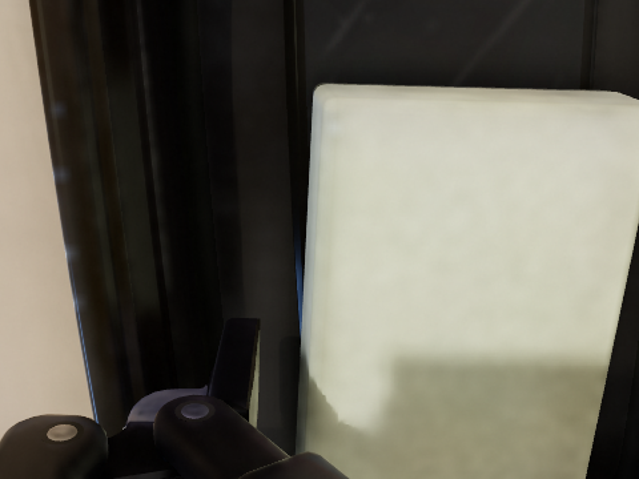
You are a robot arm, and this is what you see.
* **est. distance the sponge at (503, 337) to the point at (497, 230):** 1 in.
* **camera-to-point at (27, 411) distance:** 7 in.
* **the point at (497, 230) camera depth:** 6 in.
* **the sponge at (503, 337) depth from viewpoint:** 7 in.
* **depth of the point at (539, 326):** 7 in.
* **estimated depth of the point at (3, 214):** 7 in.
